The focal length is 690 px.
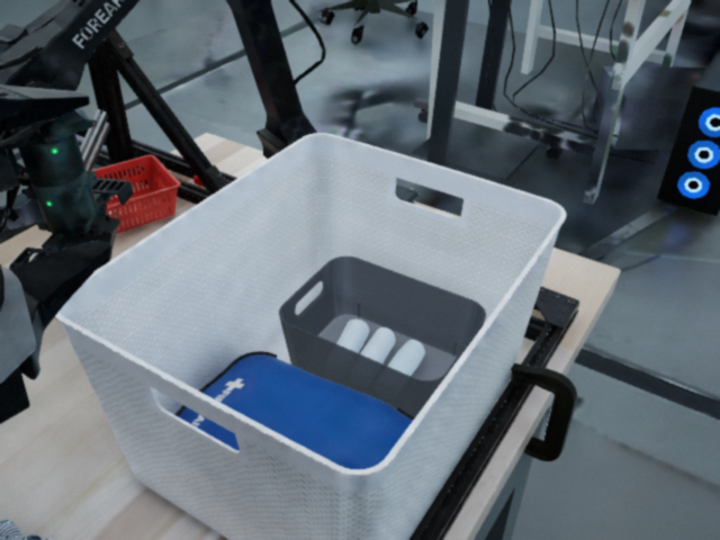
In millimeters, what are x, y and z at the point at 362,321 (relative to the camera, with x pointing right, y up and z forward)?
(3, -59, 795)

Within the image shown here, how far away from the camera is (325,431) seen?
0.620 m

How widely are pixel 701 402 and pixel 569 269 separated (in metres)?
1.169

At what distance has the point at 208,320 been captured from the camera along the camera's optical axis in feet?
2.278

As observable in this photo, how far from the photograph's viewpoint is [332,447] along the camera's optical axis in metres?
0.606

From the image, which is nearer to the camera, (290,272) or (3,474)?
(3,474)

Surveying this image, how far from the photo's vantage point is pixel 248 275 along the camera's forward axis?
730 mm

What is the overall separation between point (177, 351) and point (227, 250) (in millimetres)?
111

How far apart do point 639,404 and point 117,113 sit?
1491 millimetres

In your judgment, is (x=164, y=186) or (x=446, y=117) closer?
(x=164, y=186)

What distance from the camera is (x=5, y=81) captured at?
2.086ft

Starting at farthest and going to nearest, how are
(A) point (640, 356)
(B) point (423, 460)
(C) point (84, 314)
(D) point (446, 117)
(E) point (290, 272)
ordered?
(D) point (446, 117), (A) point (640, 356), (E) point (290, 272), (C) point (84, 314), (B) point (423, 460)

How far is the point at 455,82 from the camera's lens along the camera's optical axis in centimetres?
243.0

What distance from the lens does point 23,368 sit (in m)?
0.333

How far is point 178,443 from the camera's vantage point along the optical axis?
530 millimetres

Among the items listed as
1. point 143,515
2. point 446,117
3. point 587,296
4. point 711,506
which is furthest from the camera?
point 446,117

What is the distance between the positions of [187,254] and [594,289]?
0.531 metres

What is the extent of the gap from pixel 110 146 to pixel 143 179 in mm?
98

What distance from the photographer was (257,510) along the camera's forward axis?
52.1cm

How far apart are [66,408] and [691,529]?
1.404 meters

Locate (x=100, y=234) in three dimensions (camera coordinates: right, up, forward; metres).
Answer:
(-0.302, 0.041, 0.800)

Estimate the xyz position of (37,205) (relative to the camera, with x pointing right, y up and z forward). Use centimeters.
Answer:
(-35.8, 7.2, 76.4)

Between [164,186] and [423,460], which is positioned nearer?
[423,460]
